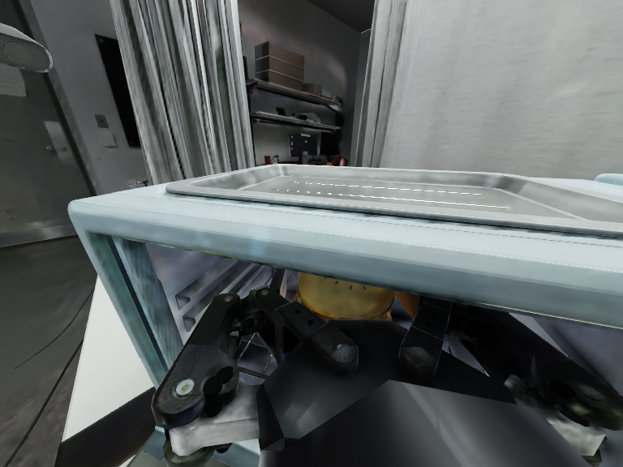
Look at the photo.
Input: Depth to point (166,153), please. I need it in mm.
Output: Approximately 1459 millimeters.
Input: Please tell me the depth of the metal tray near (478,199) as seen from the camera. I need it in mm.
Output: Approximately 129 millimeters.
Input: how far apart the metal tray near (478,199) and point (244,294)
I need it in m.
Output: Approximately 0.225 meters.
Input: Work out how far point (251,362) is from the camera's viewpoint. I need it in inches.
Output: Approximately 7.5 inches.
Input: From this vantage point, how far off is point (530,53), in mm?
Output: Approximately 660 millimeters.
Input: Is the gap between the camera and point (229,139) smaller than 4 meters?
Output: Yes.
